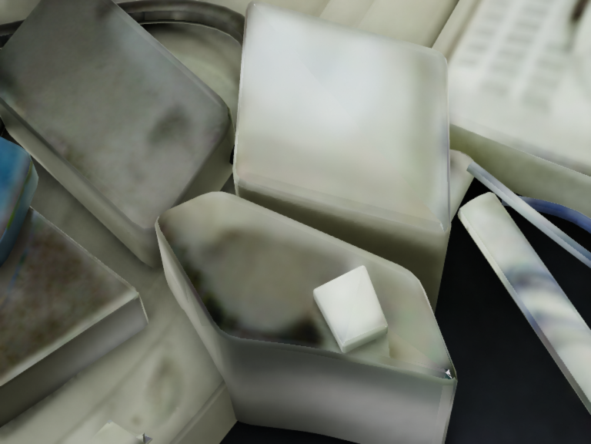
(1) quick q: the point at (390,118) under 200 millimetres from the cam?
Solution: No.
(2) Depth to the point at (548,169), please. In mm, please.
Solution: 447 millimetres.
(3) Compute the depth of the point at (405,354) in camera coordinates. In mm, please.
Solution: 398 millimetres.
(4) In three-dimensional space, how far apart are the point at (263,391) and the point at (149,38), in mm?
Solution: 104 millimetres.
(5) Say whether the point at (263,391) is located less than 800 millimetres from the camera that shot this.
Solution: Yes.
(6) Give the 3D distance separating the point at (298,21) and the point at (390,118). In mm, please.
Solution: 39 millimetres.
